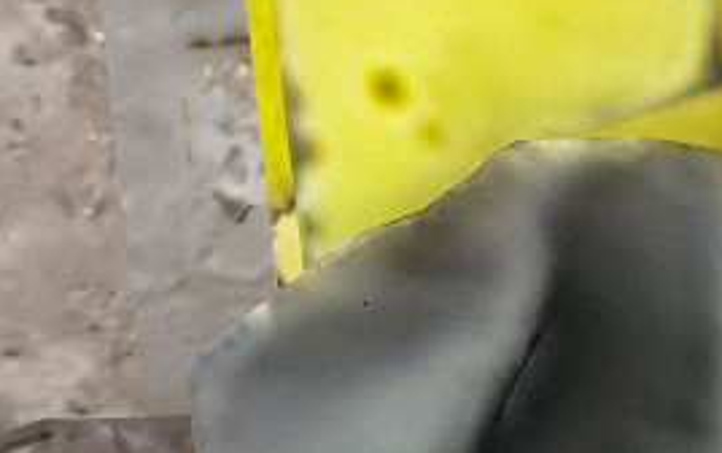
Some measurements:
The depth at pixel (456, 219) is 13.6cm.
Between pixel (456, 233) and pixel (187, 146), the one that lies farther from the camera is pixel (187, 146).
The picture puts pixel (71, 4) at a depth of 85.8cm.
